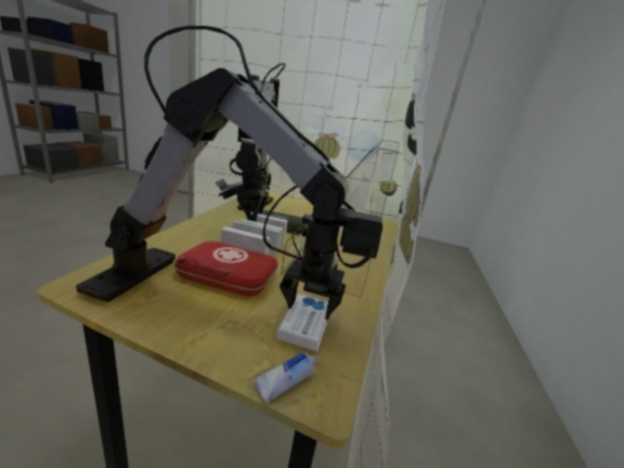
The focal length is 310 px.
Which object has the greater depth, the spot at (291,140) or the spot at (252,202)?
The spot at (252,202).
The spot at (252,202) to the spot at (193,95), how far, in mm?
395 mm.
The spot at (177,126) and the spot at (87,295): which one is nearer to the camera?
The spot at (177,126).
